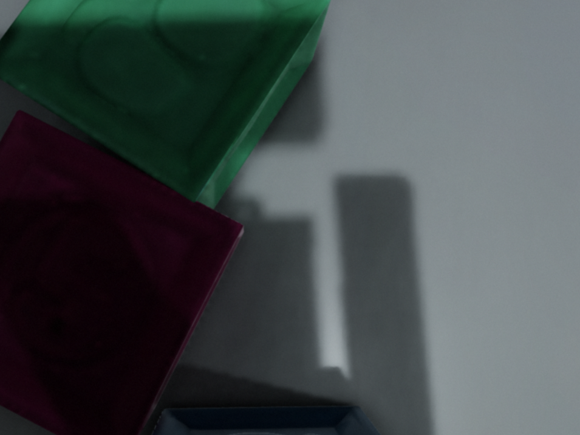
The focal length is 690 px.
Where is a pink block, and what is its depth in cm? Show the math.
Pixel: (132, 266)
Edge pixels: (4, 407), (130, 166)
Size in the image = sqrt((130 - 4)^2 + (407 - 166)^2) = 272 px
Physical size ≈ 5.4 cm
Distance = focal length * physical size / size in the image = 690 * 5.4 / 272 = 13.7 cm
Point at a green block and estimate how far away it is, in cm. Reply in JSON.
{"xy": [183, 50], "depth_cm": 14.9}
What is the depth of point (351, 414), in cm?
18.3
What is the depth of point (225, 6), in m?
0.150
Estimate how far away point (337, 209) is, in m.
0.197
